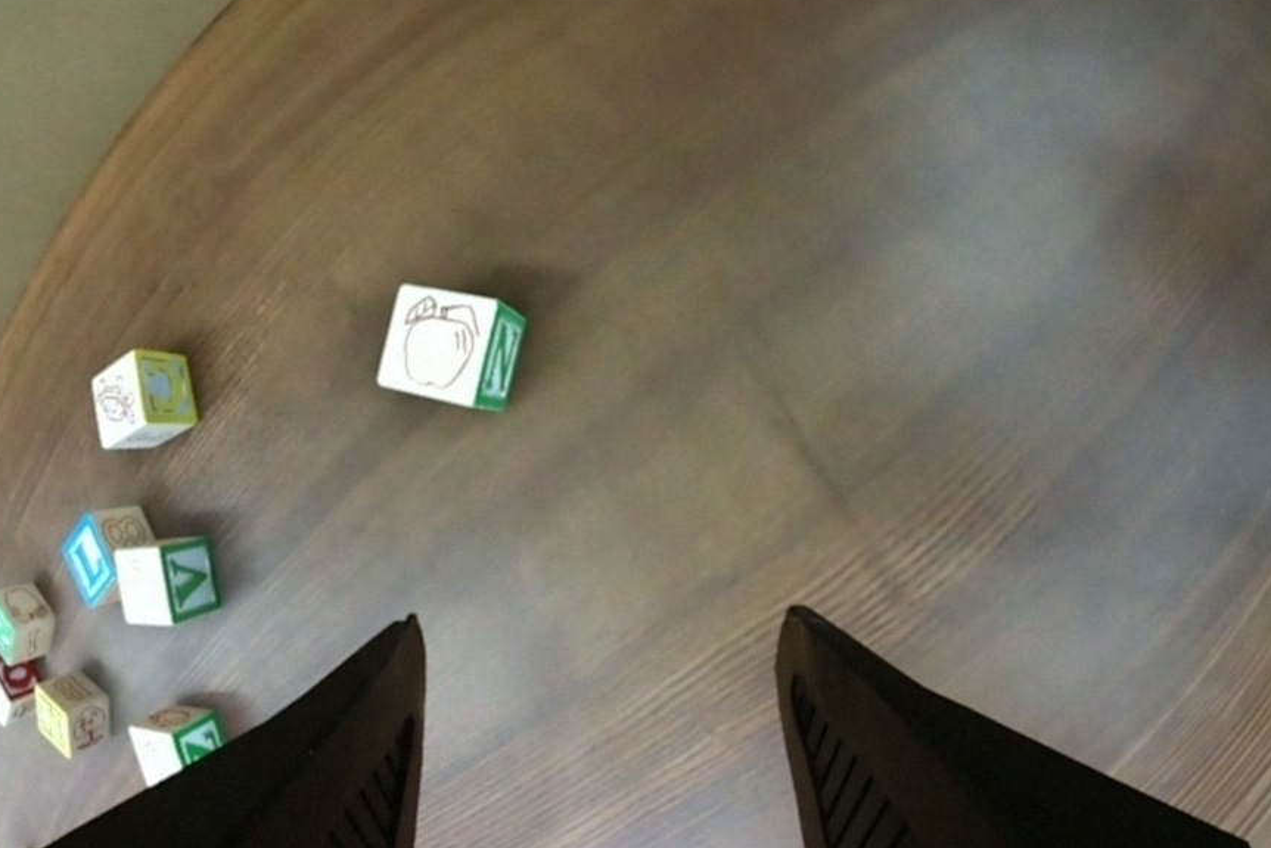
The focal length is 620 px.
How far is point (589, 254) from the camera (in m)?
0.183
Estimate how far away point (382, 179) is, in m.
0.192
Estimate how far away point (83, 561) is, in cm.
18.9
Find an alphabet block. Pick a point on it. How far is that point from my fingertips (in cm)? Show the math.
Where the fingertips would meet: at (600, 645), depth ≈ 9.9 cm
Alphabet block: at (438, 329), depth ≈ 16.0 cm
Forward = object depth − fingertip depth = 16.0 − 9.9 = 6.1 cm
Right of the fingertips ≈ -4.3 cm
Down from the fingertips ≈ -6.7 cm
Total distance = √(forward² + right² + down²) = √(6.1² + (-4.3)² + (-6.7)²) = 10.0 cm
